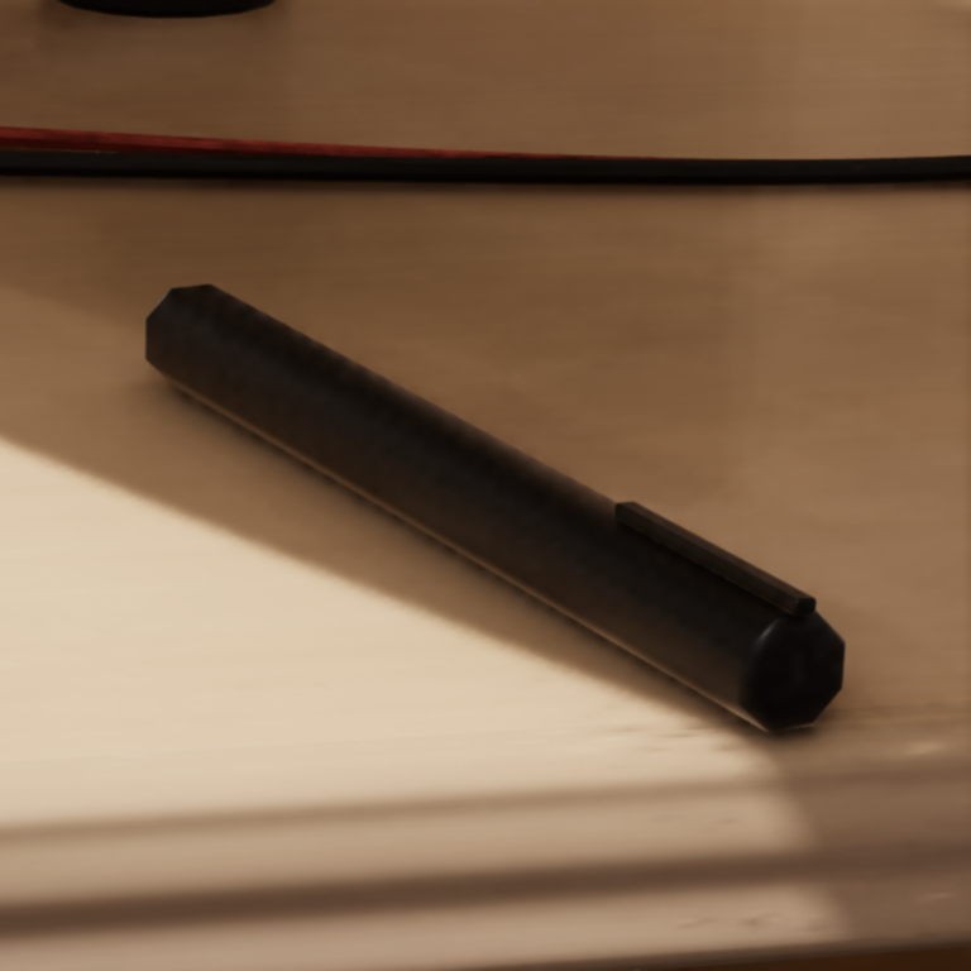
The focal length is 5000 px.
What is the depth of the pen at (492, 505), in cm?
63.6
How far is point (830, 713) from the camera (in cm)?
57.4
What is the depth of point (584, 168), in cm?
81.0
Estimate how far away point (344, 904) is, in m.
0.556
